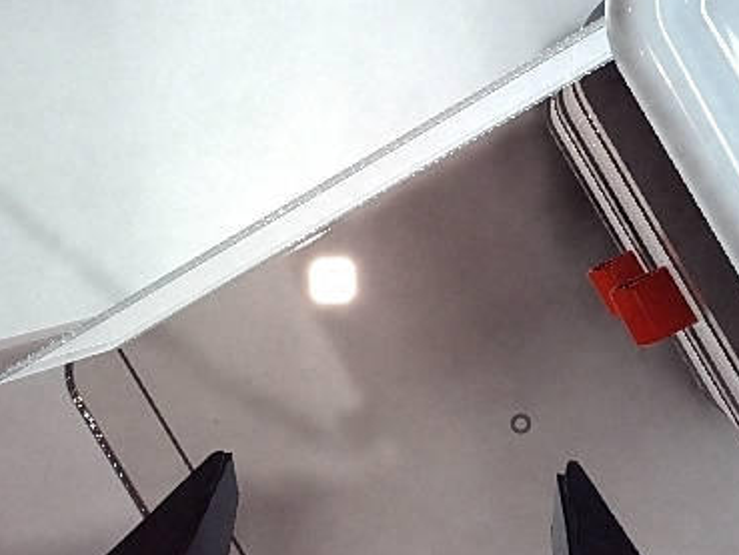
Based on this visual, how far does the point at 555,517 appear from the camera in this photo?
0.340 ft

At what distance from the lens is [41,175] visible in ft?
0.941

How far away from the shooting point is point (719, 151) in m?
0.102

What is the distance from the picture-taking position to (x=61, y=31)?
0.917 ft

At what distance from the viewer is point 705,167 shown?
103 mm

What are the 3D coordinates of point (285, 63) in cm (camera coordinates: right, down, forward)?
(-2.8, -7.3, 26.8)

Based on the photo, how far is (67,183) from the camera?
286mm

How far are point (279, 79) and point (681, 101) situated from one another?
187 millimetres

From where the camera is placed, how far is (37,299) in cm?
29.3

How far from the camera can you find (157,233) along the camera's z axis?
282mm

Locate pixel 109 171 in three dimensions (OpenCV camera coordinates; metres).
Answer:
(-0.089, -0.037, 0.283)

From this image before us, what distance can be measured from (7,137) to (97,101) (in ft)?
0.114

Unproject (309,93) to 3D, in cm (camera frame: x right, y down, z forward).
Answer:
(-2.0, -6.3, 26.8)

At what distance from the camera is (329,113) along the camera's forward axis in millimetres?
267
